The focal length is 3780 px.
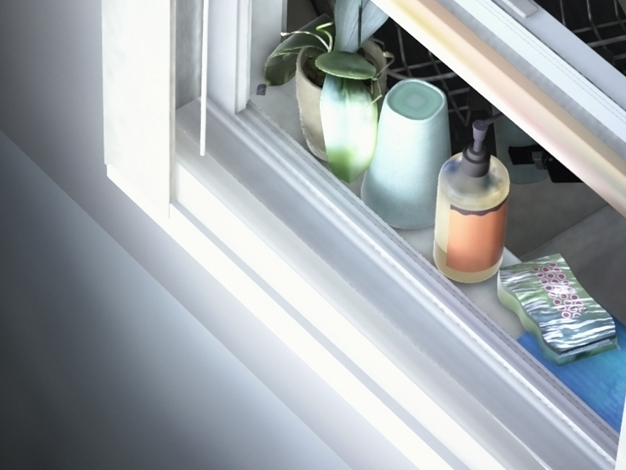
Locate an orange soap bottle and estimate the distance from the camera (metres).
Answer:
[471,237], 3.470 metres

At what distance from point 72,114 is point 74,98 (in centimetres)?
2.7

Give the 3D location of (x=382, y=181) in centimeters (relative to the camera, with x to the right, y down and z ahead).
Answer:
(6.5, -5.0, 354.3)

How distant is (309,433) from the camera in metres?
3.656

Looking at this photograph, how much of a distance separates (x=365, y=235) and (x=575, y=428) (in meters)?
0.290

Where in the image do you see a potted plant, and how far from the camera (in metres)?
(340, 50), 3.547 metres

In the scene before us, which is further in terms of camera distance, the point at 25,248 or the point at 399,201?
the point at 25,248

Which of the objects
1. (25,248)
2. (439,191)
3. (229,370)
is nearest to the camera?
(439,191)

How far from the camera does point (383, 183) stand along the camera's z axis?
3.543m

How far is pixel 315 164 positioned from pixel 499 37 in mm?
495

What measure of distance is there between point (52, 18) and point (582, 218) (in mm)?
625

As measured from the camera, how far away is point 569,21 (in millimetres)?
4107

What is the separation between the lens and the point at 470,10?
309.8 centimetres

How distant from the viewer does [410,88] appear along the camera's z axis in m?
3.513

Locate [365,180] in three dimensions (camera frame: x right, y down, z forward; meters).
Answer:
(0.050, -0.052, 3.572)

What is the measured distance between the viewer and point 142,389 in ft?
12.896

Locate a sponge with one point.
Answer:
(581, 334)

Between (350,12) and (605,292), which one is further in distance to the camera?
(605,292)

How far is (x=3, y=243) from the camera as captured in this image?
13.267 feet

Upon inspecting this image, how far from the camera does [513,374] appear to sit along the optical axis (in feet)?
11.096
